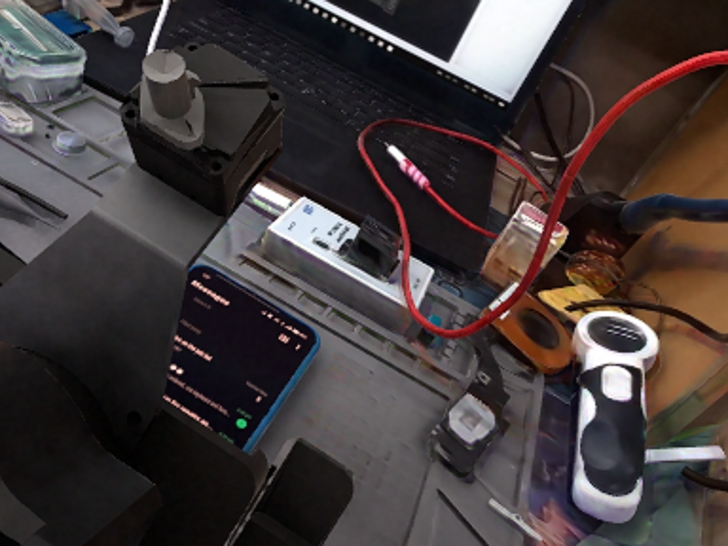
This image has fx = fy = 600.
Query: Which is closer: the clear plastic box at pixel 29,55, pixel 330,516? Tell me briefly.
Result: Pixel 330,516 is closer.
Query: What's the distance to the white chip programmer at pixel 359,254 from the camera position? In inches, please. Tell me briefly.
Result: Somewhere near 13.2 inches.
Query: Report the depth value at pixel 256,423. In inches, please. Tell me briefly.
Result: The depth is 9.8 inches.
